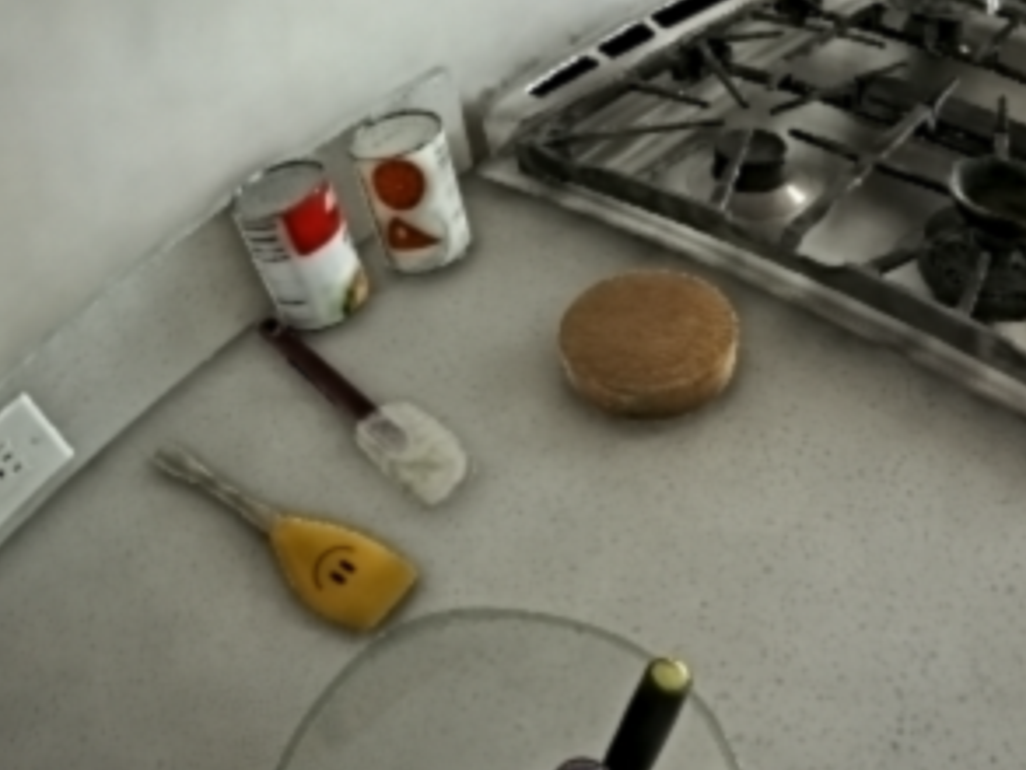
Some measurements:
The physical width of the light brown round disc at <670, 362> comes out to 4 in.
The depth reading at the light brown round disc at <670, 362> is 19 in.
